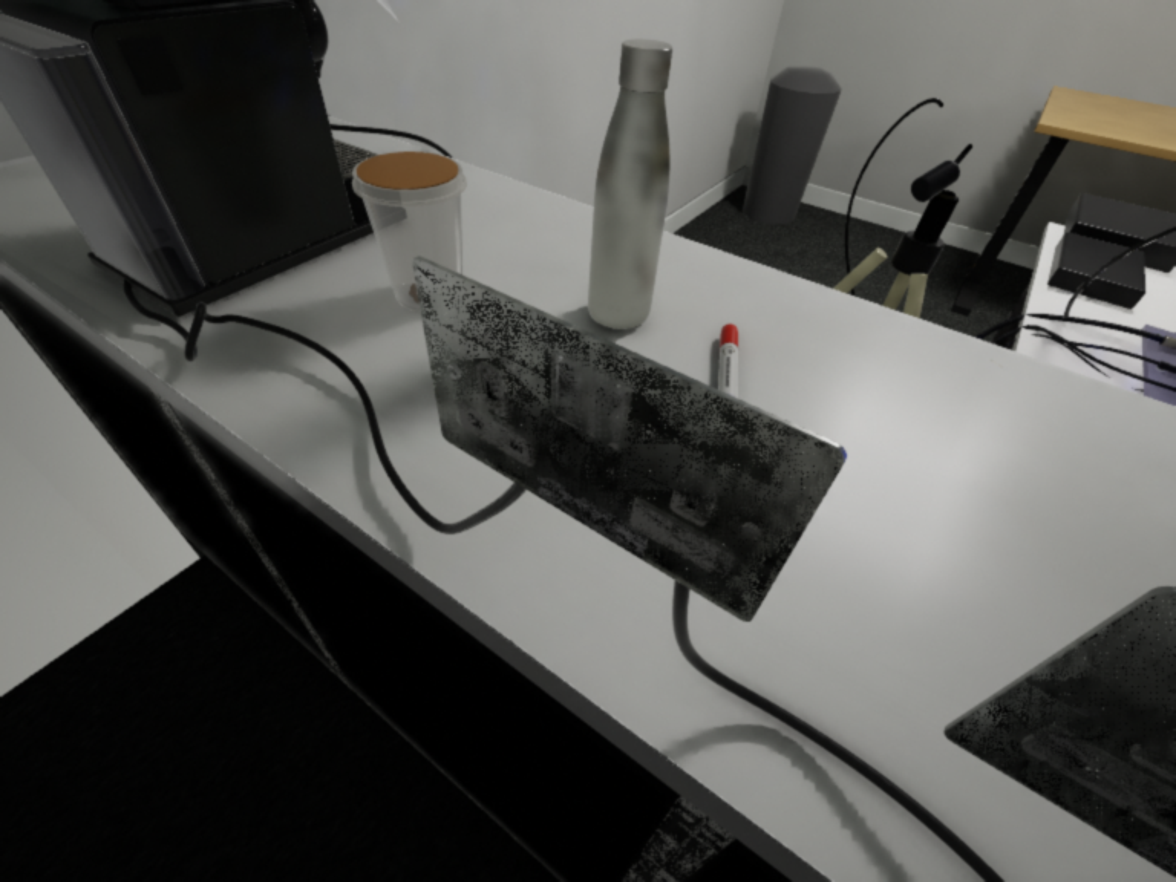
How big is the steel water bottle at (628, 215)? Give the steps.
Real span ≈ 21.3 cm
Opposite edges: (616, 328), (642, 92)
Apparent span = √((642 − 616)² + (328 − 92)²) = 237 px
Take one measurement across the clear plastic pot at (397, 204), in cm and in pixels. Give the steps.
Real span ≈ 8.9 cm
Opposite edges: (376, 241), (460, 209)
Apparent span = √((460 − 376)² + (241 − 209)²) = 90 px
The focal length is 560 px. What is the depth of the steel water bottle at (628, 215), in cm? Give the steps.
Distance = focal length × real span ÷ apparent span = 560 × 21.3 ÷ 237 = 50.3 cm
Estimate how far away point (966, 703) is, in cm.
33.7
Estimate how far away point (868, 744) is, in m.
0.318
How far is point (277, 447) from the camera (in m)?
0.452
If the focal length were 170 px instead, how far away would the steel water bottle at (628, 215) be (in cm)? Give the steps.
Distance = focal length × real span ÷ apparent span = 170 × 21.3 ÷ 237 = 15.3 cm
